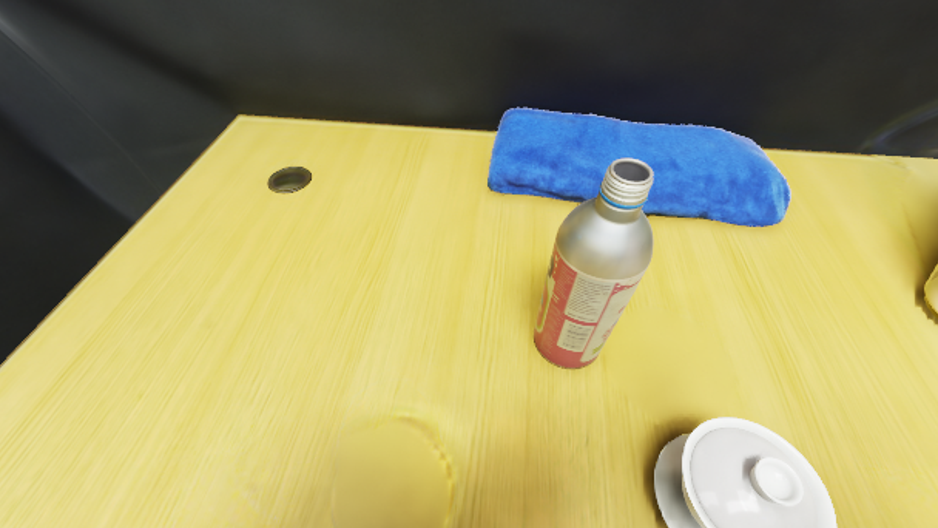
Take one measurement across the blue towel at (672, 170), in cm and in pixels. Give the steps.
Real span ≈ 37.0 cm
Endpoints: (492, 150), (788, 183)
Apparent span = √((788 − 492)² + (183 − 150)²) = 298 px
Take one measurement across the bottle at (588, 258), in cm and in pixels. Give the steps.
Real span ≈ 6.2 cm
Endpoints: (555, 242), (638, 283)
Apparent span = √((638 − 555)² + (283 − 242)²) = 93 px
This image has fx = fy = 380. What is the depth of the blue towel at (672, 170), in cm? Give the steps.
Depth = focal length × real span / apparent span = 380 × 37.0 / 298 = 47.2 cm
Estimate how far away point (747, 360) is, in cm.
35.9
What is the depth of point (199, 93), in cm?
60.4
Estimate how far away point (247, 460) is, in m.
0.304
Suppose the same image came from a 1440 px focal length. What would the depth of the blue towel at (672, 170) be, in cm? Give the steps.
Depth = focal length × real span / apparent span = 1440 × 37.0 / 298 = 178.8 cm
